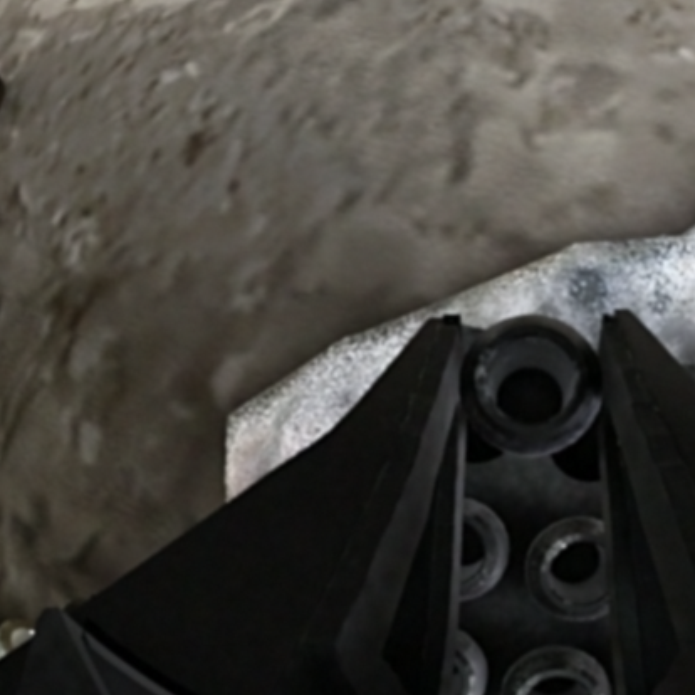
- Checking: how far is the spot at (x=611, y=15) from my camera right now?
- 17.8 centimeters
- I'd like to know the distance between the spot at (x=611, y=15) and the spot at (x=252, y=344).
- 15.4 centimeters
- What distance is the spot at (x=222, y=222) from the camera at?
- 19.5 centimeters
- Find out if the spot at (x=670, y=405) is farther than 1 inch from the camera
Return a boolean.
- true
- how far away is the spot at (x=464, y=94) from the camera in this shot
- 18.4 centimeters
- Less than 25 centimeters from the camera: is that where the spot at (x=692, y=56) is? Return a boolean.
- true
